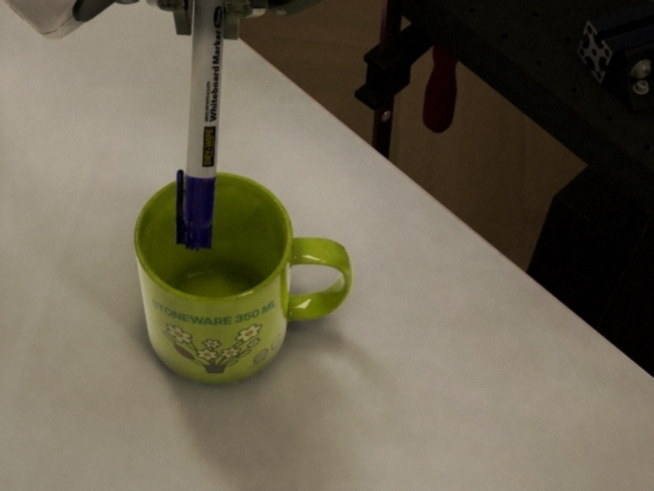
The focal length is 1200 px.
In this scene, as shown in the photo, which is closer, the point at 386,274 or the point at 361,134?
the point at 386,274

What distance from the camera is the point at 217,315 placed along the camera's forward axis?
2.102 ft

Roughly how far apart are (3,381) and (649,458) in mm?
377

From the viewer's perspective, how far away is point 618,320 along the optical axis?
98.6cm

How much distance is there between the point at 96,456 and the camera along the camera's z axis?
67.9 centimetres

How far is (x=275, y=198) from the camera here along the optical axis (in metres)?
0.667

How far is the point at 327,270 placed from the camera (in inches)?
29.78

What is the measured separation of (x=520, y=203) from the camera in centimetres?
169.3

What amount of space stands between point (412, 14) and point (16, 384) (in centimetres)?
36.8

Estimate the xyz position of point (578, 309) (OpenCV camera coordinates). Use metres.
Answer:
(0.263, 0.067, 1.259)

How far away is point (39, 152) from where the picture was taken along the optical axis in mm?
795

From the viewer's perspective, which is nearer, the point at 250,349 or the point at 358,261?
the point at 250,349

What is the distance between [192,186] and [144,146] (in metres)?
0.223

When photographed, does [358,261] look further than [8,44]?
No

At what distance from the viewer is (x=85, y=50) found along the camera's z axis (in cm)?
84.7

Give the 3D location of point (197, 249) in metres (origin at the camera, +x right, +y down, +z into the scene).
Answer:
(-0.065, 0.002, 0.599)

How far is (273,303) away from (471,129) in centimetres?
114.7
